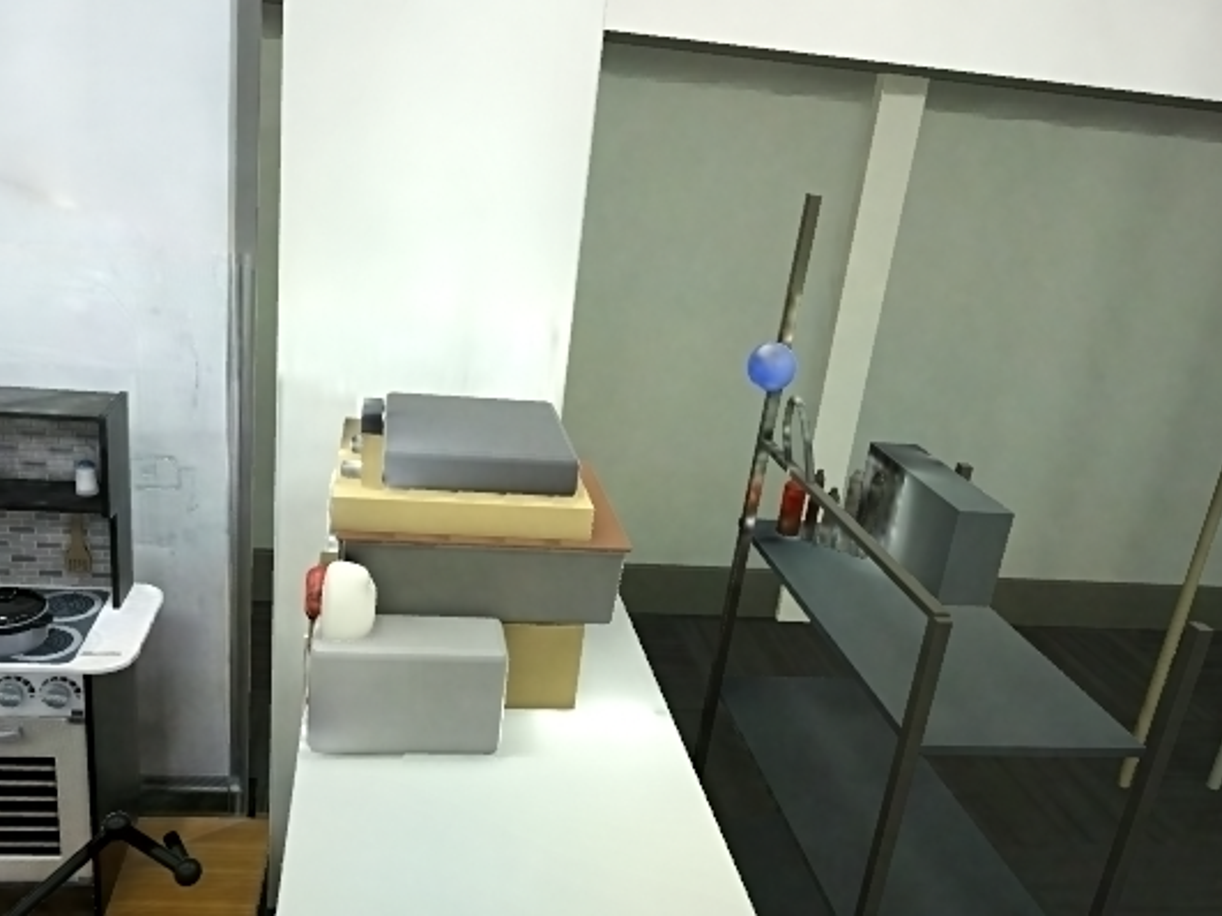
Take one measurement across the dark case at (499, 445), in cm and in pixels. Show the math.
Actual span ≈ 22.4 cm
Edges: (384, 439), (574, 449)
Span in the image = sqrt((574 - 384)^2 + (449 - 439)^2) = 190 px
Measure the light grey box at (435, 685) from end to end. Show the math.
Actual span ≈ 21.7 cm
Edges: (308, 682), (506, 687)
Span in the image = sqrt((506 - 308)^2 + (687 - 682)^2) = 198 px
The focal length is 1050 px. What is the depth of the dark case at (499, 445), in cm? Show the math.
Distance = focal length * actual span / span in the image = 1050 * 22.4 / 190 = 123.8 cm
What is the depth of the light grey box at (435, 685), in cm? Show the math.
Distance = focal length * actual span / span in the image = 1050 * 21.7 / 198 = 115.1 cm
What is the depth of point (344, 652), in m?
1.138
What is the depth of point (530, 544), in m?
1.204
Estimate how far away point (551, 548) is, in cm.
120.9
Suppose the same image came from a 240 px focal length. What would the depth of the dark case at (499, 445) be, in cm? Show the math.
Distance = focal length * actual span / span in the image = 240 * 22.4 / 190 = 28.3 cm
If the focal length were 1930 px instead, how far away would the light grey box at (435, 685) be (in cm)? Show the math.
Distance = focal length * actual span / span in the image = 1930 * 21.7 / 198 = 211.5 cm
